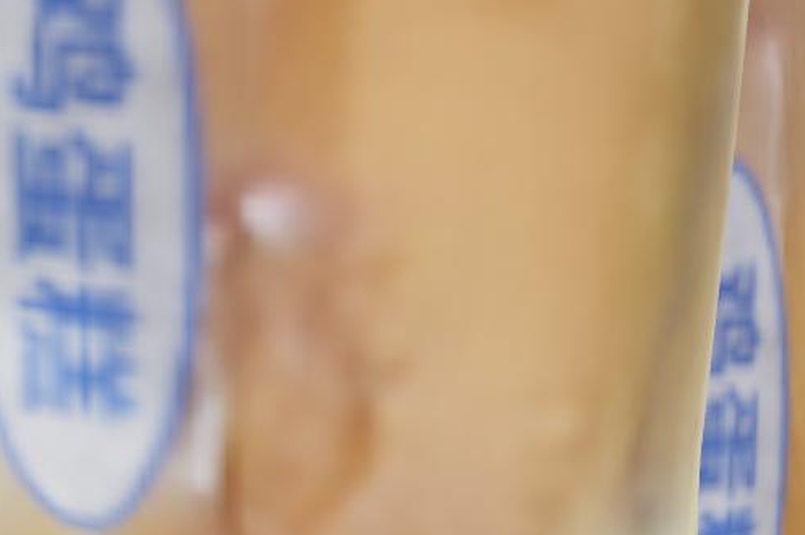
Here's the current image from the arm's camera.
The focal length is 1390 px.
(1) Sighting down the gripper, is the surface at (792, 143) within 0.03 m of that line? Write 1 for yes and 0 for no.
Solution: 0
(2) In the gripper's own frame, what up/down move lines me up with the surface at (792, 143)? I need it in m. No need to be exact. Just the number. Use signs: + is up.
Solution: -0.02
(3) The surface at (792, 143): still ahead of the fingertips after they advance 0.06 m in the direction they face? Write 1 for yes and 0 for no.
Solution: 0
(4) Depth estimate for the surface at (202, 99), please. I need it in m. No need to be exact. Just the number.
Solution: 0.11
